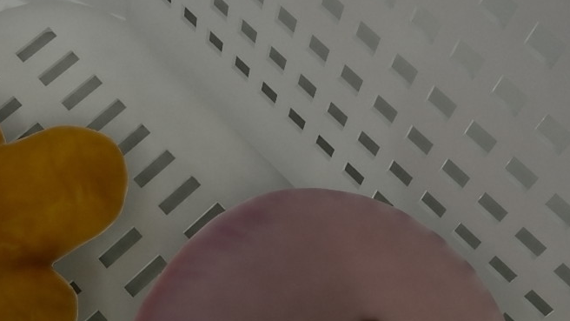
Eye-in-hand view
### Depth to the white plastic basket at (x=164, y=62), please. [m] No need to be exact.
roughly 0.22 metres

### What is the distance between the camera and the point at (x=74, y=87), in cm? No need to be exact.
roughly 22 centimetres

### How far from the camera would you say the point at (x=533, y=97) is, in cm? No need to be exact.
roughly 13 centimetres

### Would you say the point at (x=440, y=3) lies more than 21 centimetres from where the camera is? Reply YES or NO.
NO

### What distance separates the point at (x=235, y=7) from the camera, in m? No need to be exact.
roughly 0.19 metres

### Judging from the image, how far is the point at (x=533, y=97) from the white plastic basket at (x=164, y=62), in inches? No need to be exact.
roughly 5 inches

